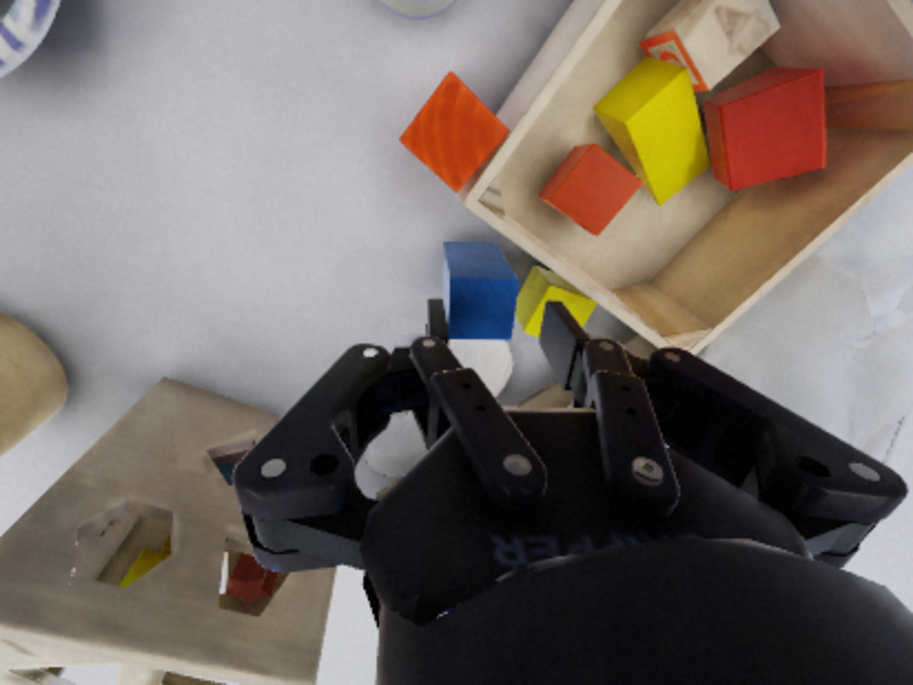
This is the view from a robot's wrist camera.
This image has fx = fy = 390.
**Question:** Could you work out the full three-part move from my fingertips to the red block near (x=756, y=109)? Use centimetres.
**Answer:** right 11.0 cm, up 8.0 cm, forward 3.2 cm

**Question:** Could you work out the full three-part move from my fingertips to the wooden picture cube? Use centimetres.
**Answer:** right 8.2 cm, up 10.2 cm, forward 3.2 cm

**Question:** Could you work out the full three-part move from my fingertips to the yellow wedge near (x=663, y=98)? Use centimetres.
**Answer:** right 7.2 cm, up 8.4 cm, forward 3.7 cm

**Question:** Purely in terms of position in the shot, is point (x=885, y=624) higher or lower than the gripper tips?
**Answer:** lower

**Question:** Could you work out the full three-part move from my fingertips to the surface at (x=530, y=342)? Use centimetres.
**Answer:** right 3.9 cm, down 5.0 cm, forward 6.2 cm

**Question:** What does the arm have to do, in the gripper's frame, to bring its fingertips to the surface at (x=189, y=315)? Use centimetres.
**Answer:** left 17.2 cm, down 2.9 cm, forward 6.1 cm

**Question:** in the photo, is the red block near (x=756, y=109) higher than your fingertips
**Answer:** yes

